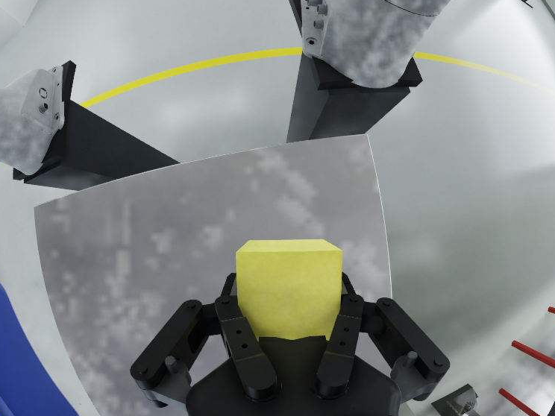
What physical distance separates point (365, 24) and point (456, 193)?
1319mm

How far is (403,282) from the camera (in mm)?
1100

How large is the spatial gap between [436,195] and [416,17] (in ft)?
3.972

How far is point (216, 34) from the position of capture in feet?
3.684

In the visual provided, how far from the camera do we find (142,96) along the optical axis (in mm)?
1105

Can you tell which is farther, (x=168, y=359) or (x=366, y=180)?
(x=366, y=180)

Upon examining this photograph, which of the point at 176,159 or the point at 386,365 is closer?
the point at 386,365

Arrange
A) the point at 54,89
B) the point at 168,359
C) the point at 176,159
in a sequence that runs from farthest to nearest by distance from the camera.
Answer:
1. the point at 176,159
2. the point at 54,89
3. the point at 168,359

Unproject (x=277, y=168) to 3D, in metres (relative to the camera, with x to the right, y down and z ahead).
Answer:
(0.000, -0.049, 0.301)

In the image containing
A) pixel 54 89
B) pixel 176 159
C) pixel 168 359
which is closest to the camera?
pixel 168 359

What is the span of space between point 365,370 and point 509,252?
6.281 ft

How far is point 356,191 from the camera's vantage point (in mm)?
302

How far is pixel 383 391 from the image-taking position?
0.066 meters

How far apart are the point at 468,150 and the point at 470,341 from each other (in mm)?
1269

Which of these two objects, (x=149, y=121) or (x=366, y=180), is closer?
(x=366, y=180)

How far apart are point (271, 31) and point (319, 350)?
4.898 feet

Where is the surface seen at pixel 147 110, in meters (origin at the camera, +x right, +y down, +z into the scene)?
(-0.705, -0.526, 1.103)

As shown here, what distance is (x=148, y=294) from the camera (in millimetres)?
293

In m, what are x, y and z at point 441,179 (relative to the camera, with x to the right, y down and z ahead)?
(0.907, -0.159, 1.119)

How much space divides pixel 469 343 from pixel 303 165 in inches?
70.78

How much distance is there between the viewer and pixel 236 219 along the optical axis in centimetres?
29.8

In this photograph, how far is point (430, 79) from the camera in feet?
3.735

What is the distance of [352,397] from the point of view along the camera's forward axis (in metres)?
0.066
